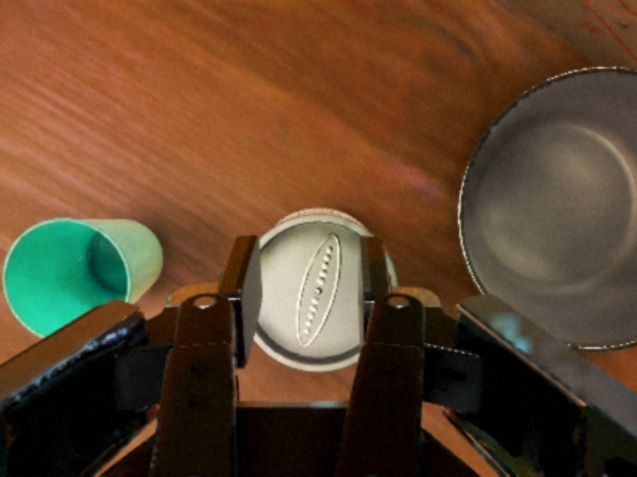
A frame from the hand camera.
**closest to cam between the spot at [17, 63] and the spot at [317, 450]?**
the spot at [317, 450]

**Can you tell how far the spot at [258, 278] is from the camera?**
about 170 millimeters

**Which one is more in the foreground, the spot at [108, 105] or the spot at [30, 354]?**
the spot at [30, 354]

